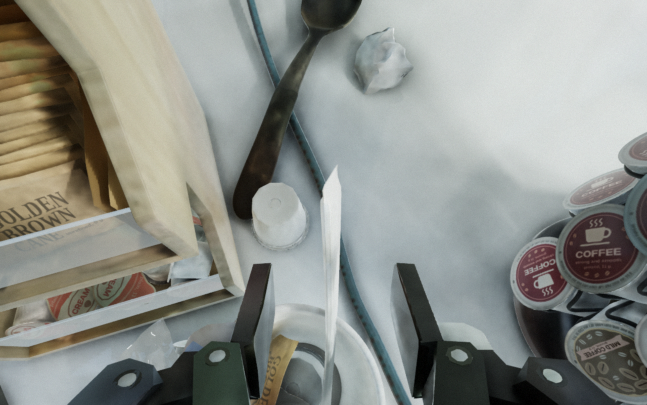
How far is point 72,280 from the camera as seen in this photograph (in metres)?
0.18

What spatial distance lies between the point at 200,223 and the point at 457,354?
0.23 metres

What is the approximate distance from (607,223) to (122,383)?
23.3 cm

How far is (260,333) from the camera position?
10.6 centimetres

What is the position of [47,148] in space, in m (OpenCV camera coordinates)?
(-0.114, -0.022, 0.160)

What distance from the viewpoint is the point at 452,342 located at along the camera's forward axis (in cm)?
9.4

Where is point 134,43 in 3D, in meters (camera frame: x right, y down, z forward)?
(-0.087, -0.073, 0.180)

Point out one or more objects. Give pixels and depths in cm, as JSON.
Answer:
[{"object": "long thin white strip", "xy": [333, 197], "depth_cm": 13.3}, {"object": "black spoon", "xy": [272, 127], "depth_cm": 33.6}, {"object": "crumpled napkin", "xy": [380, 65], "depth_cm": 36.5}, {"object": "wooden condiment organizer", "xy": [126, 42], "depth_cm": 16.6}]

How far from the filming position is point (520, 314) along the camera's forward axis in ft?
0.99

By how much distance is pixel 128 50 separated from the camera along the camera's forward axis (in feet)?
0.54

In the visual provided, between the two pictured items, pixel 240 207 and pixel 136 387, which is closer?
pixel 136 387

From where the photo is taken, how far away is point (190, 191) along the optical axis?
0.714 ft

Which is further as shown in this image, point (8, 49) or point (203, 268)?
point (203, 268)

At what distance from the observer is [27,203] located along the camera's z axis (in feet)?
0.53

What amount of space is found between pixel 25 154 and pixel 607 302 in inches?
13.25

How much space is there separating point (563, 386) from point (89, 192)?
180mm

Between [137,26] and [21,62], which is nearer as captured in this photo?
[21,62]

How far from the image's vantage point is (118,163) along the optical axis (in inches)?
5.33
